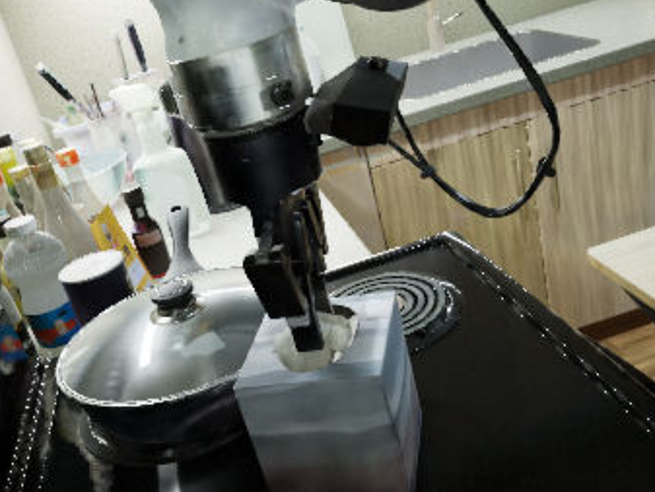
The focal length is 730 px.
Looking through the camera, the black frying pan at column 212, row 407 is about six hundred forty-eight millimetres away.
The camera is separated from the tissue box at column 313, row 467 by five hundred fifty-four millimetres.
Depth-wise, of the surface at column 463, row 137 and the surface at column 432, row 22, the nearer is the surface at column 463, row 137.
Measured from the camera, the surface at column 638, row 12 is two thousand one hundred ten millimetres away.
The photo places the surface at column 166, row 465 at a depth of six hundred seventy-eight millimetres.
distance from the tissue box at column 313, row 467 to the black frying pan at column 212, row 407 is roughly one hundred thirty-three millimetres
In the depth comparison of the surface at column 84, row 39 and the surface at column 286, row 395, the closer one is the surface at column 286, row 395.
